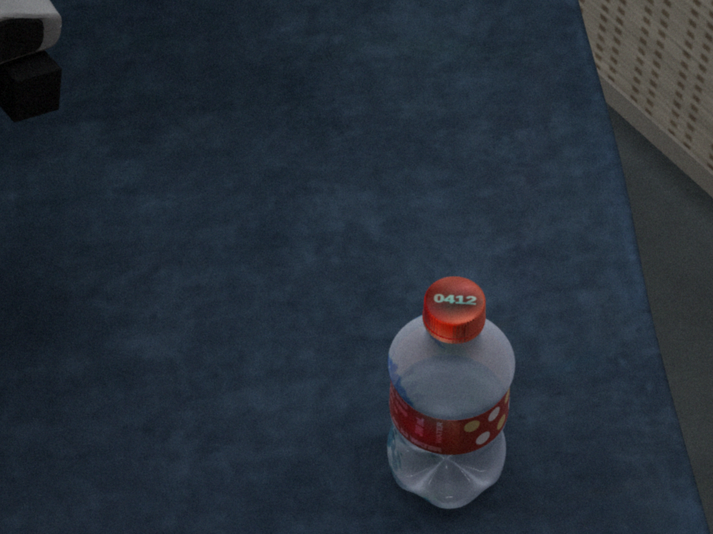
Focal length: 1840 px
<question>Guess how far the clear bottle at [450, 471] is from the lens. In cm, please.</question>
<answer>About 94.3 cm.</answer>
<question>What's the camera's distance to the surface at [254, 486]? In cm, please.</question>
<answer>About 98.8 cm.</answer>
<question>What distance is the surface at [373, 468] from the camera at? In cm, please.</question>
<answer>About 99.5 cm.</answer>
<question>Calculate the distance from the clear bottle at [450, 471] to the surface at [254, 486]. In cm, please.</question>
<answer>About 11.4 cm.</answer>
<question>I want to know how far the surface at [257, 513] is from the surface at [444, 521]. In cm, please.</question>
<answer>About 10.0 cm.</answer>
<question>Estimate the camera's range to the surface at [444, 521]. In cm, please.</question>
<answer>About 97.4 cm.</answer>
